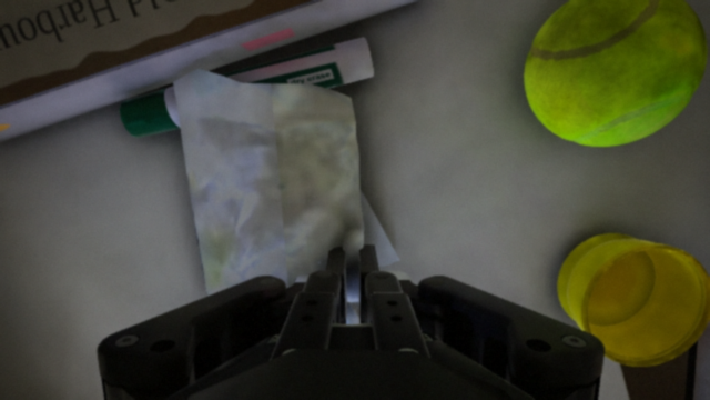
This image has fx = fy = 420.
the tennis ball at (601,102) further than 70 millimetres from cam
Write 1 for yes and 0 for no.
1
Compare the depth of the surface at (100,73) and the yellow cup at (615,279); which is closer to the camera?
the surface at (100,73)
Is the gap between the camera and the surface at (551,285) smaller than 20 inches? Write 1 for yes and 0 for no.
1
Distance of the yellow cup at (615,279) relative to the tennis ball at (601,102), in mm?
112 millimetres
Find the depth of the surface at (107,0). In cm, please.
14.7 centimetres
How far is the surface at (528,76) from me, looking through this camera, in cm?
17.6 centimetres
